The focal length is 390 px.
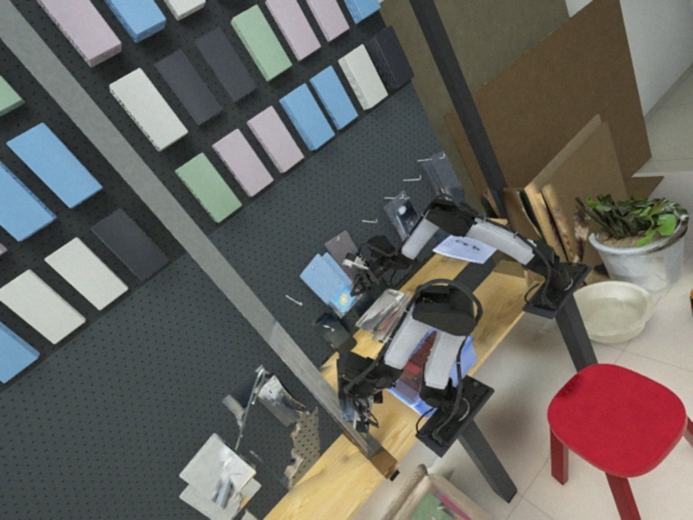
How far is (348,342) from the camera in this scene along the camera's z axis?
4.609 ft

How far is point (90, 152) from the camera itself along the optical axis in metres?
0.993

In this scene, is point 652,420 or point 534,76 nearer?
point 652,420

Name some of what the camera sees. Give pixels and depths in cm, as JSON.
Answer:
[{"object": "hanging blue cases", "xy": [325, 273], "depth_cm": 131.3}, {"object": "white plant pot", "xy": [623, 246], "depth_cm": 144.1}, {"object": "cardboard box", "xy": [429, 481], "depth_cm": 125.9}, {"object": "red stool", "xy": [632, 409], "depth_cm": 94.7}, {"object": "hanging packages", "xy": [214, 496], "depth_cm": 112.4}]

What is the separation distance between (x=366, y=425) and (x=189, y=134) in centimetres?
93.4

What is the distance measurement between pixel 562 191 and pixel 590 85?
2.511 ft

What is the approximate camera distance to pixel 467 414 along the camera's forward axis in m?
0.995

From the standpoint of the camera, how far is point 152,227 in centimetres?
108.7

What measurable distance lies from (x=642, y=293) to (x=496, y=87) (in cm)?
95.8

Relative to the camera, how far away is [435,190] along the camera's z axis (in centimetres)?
151.2

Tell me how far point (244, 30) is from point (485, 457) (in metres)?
1.375

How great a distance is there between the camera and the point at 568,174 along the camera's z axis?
4.693 feet

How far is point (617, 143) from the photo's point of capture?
197.6 centimetres

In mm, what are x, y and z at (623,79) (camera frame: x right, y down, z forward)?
(1355, -879, 1900)

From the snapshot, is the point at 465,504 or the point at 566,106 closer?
the point at 465,504

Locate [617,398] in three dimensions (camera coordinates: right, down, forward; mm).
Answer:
(686, 351, 984)

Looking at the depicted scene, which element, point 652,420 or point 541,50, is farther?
point 541,50

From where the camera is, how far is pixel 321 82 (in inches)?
49.02
